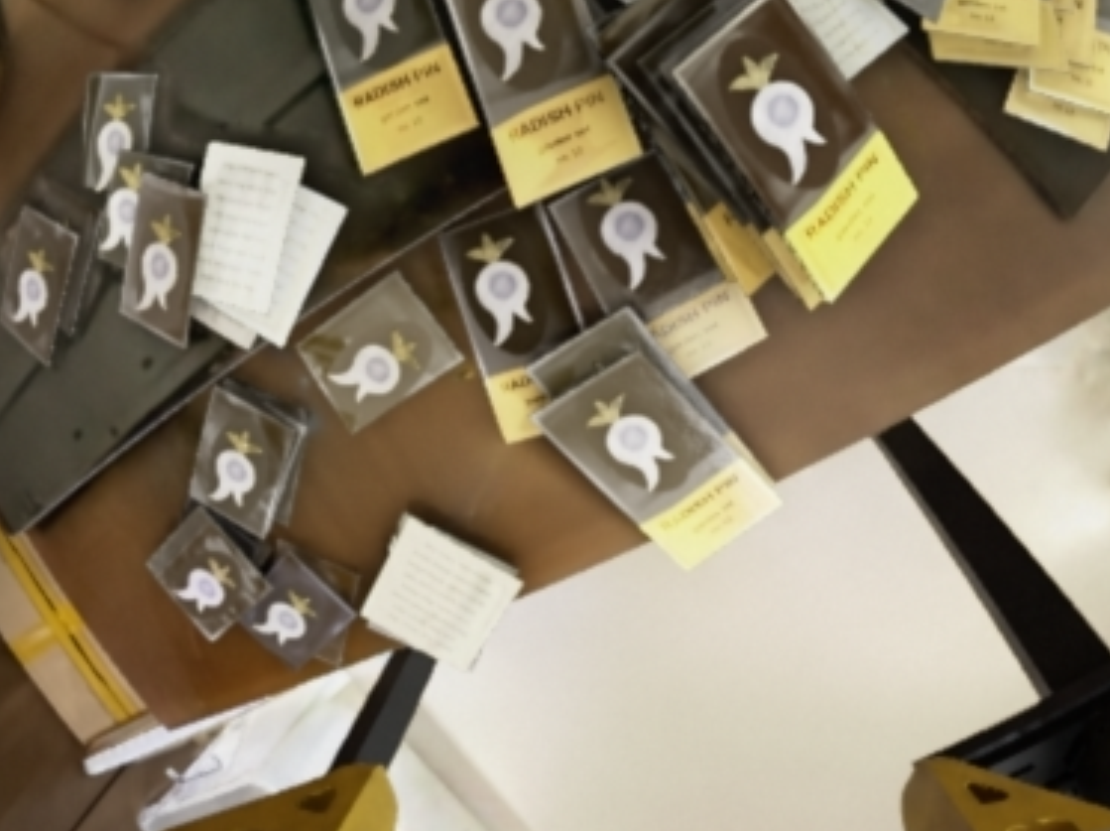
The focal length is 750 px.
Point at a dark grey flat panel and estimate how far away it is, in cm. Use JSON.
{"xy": [1, 427], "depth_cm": 28.4}
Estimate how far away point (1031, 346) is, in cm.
26.2
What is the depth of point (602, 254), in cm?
26.1
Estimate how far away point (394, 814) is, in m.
0.105
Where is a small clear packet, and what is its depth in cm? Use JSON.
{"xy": [227, 448], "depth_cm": 28.3}
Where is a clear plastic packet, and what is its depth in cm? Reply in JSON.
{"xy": [364, 358], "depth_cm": 27.5}
